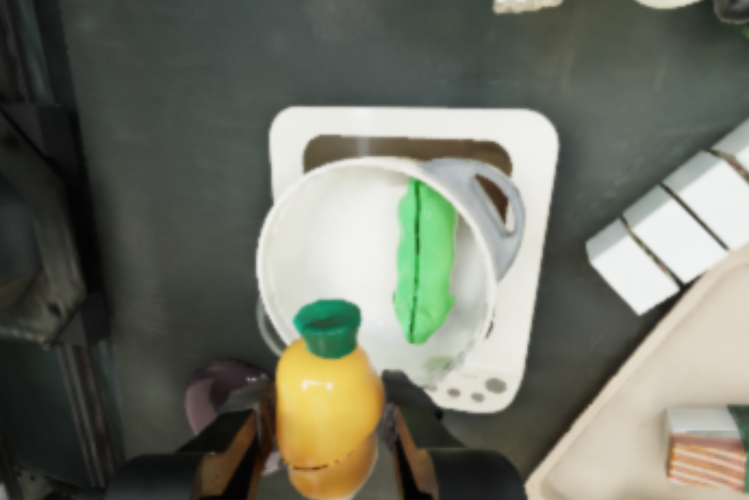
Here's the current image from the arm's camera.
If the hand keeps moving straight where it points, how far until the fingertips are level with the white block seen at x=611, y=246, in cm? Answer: Only counting the approach direction, the white block seen at x=611, y=246 is forward of the fingertip plane by 7.2 cm.
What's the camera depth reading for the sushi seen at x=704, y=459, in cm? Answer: The sushi seen at x=704, y=459 sits 26.4 cm from the camera.
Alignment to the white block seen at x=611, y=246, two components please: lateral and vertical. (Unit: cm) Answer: To line the gripper up with the white block seen at x=611, y=246, it should move 13.4 cm to the right and 3.0 cm up.
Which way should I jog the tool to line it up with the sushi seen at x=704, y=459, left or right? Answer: In this image, the sushi seen at x=704, y=459 sits on the gripper's right.
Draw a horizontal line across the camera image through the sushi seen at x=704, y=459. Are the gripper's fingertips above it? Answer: Yes.
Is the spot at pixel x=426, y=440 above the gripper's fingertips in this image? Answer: No.
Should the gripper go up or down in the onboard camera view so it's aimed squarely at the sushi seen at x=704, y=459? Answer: In my own camera frame, to point at the sushi seen at x=704, y=459 I have to go down.
